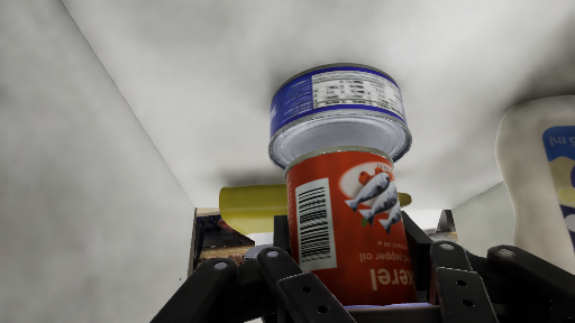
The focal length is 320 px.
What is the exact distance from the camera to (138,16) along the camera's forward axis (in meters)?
0.146

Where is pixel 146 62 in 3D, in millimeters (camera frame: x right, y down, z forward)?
(-75, -53, 172)

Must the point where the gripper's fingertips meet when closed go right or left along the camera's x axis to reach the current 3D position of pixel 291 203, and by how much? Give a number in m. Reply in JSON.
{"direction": "left", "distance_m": 0.025}

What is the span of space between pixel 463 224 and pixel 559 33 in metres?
0.296

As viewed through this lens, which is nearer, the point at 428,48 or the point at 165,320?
the point at 165,320

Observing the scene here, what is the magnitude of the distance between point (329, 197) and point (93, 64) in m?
0.137

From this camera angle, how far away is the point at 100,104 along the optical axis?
17.2cm

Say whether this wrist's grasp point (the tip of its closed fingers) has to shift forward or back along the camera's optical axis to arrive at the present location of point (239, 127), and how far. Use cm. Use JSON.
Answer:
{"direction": "forward", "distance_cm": 6.4}

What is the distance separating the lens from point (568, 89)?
0.649ft

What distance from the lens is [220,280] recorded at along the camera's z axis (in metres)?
0.104

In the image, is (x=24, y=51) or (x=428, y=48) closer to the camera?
(x=24, y=51)

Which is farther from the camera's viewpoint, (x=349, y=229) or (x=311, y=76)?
(x=311, y=76)

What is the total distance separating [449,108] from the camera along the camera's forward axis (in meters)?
0.215

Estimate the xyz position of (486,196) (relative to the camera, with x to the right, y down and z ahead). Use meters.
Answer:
(0.222, 0.039, 0.361)

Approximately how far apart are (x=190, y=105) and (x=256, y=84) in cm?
4.9

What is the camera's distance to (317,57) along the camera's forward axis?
171 millimetres

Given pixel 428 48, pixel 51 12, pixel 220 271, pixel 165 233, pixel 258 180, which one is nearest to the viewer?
pixel 220 271

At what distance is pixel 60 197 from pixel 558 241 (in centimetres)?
24.0

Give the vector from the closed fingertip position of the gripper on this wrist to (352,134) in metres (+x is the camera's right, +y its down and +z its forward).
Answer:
(0.010, -0.050, 0.012)

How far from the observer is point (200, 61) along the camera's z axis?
17.2cm

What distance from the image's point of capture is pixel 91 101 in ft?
0.536

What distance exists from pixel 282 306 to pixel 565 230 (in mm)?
162

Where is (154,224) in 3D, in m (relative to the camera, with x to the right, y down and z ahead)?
(-0.107, 0.051, 0.259)

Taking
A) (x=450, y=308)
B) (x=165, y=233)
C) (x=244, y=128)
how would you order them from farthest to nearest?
(x=165, y=233) → (x=244, y=128) → (x=450, y=308)

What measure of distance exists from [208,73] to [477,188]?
12.59 inches

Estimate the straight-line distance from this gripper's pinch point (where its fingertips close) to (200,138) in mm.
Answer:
132

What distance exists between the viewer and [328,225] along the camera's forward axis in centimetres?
12.7
